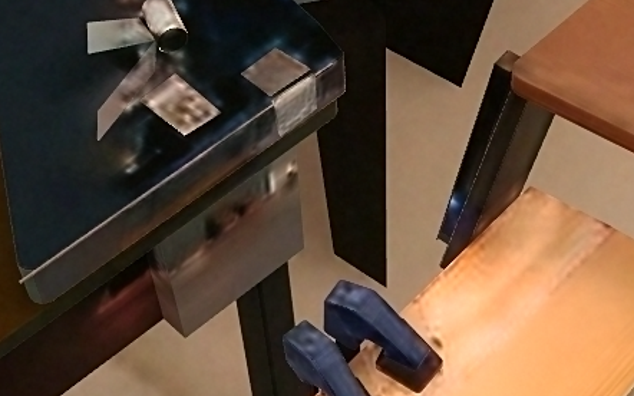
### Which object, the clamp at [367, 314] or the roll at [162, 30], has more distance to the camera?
The roll.

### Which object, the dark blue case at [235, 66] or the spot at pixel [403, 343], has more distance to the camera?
The dark blue case at [235, 66].

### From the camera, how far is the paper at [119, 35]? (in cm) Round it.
110 centimeters.

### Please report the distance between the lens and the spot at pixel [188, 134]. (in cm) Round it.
102 centimeters.

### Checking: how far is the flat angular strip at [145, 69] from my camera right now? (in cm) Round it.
107 centimeters.

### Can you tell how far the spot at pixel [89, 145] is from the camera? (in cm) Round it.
102 centimeters.

